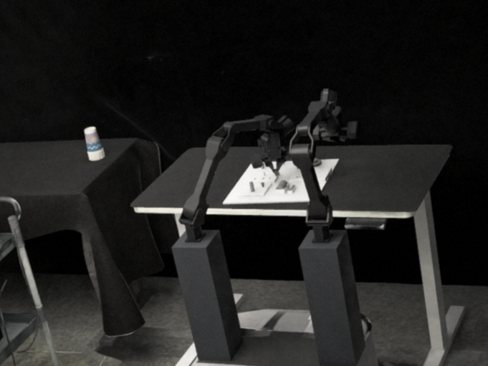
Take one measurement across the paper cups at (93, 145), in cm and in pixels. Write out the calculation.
Physical size: about 15.2 cm
Edge pixels: (89, 127), (97, 159)
Size in the image = sqrt((97 - 89)^2 + (159 - 127)^2) = 33 px
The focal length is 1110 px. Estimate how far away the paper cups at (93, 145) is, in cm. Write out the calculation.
Depth = focal length * physical size / size in the image = 1110 * 15.2 / 33 = 511.3 cm
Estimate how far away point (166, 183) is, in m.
4.684
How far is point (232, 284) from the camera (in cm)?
545.8
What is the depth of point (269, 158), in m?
4.362
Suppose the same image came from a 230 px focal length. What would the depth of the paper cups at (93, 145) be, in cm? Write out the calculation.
Depth = focal length * physical size / size in the image = 230 * 15.2 / 33 = 105.9 cm
